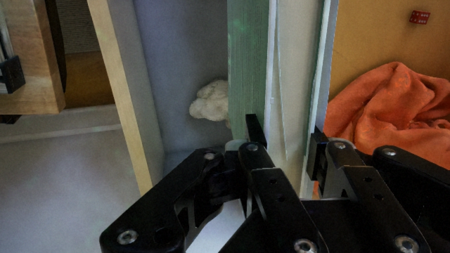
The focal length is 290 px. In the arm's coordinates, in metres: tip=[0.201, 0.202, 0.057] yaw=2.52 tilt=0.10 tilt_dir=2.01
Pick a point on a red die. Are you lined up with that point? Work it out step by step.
Red die: pixel (420, 17)
Going straight down, the gripper lands at: (269, 118)
Offset right in the image ≈ 0.243 m
Offset up in the image ≈ 0.026 m
Image right, in the arm's axes = (cos(yaw), sin(yaw)) = (cos(2.52), sin(2.52)) = (-0.813, 0.582)
Image up, in the arm's axes = (-sin(yaw), cos(yaw)) = (-0.582, -0.813)
Move = offset right × image right + offset up × image up = 0.243 × (-0.813, 0.582) + 0.026 × (-0.582, -0.813) = (-0.213, 0.120) m
Goal = tip + move = (0.201, 0.202) + (-0.213, 0.120) = (-0.012, 0.322) m
Distance to move = √((-0.213)² + 0.120²) = 0.244 m
Lined up (within 0.02 m)? 0.244 ≥ 0.02, so no
